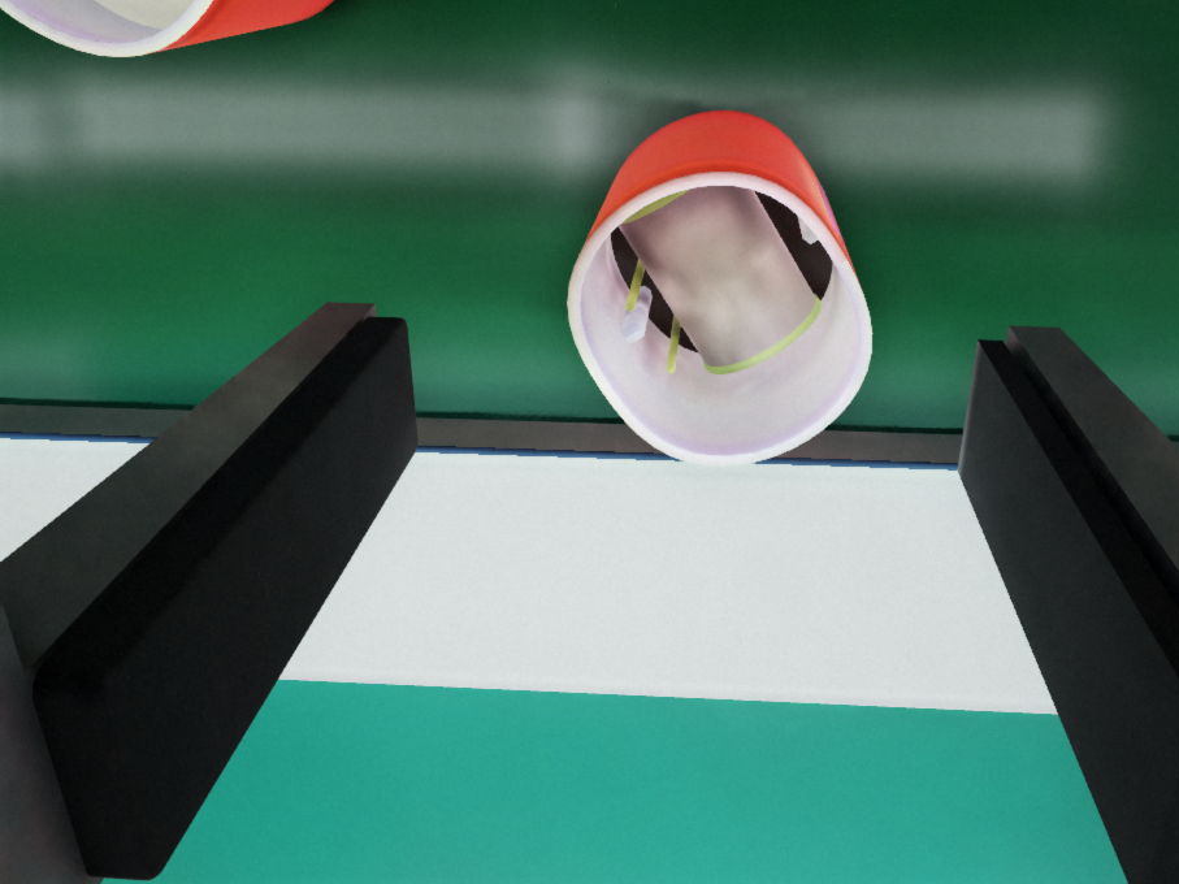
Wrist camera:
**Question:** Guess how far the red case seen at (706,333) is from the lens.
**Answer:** 4.6 inches

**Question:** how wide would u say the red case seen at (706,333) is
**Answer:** 1.1 inches

